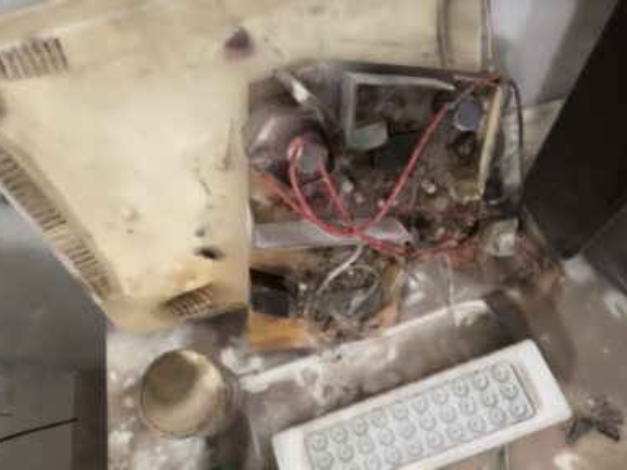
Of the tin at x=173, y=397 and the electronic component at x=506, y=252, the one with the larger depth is the electronic component.
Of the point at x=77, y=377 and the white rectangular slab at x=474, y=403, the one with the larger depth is the point at x=77, y=377.
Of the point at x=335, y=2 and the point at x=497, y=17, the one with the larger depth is the point at x=497, y=17.
